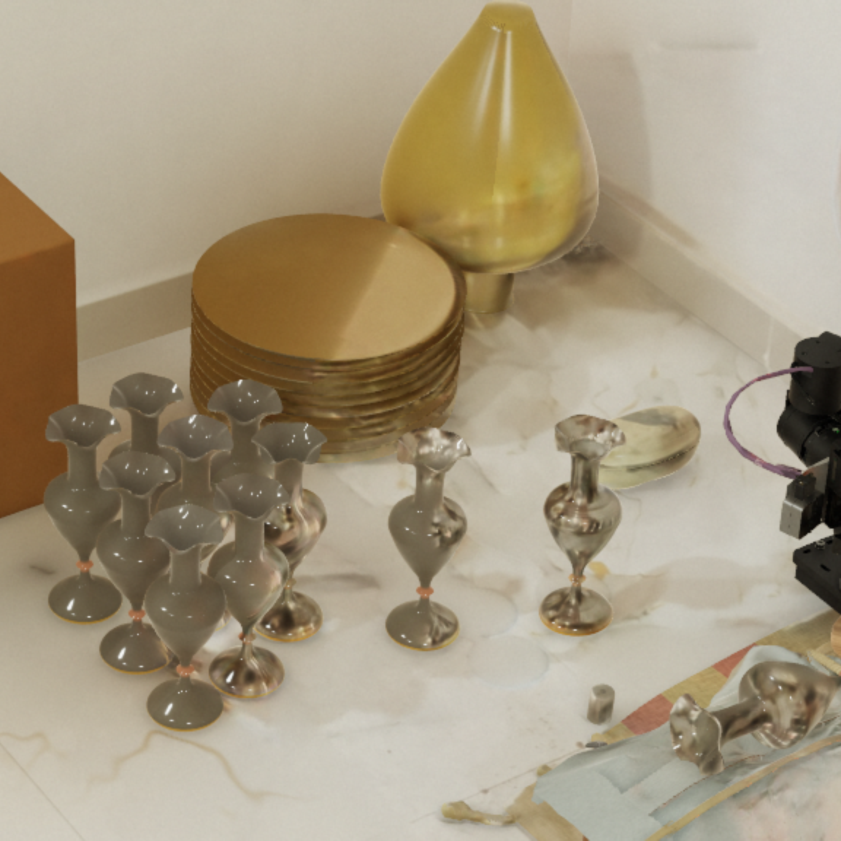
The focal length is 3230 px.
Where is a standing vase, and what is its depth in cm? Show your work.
Position in the image: (580, 530)
Opposite edges: (577, 636), (587, 414)
Span in the image = sqrt((587 - 577)^2 + (636 - 414)^2) = 222 px
Actual span ≈ 25.9 cm
Distance = focal length * actual span / span in the image = 3230 * 25.9 / 222 = 376.8 cm
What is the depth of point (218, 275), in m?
3.930
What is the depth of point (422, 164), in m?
4.000
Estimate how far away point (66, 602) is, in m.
3.611
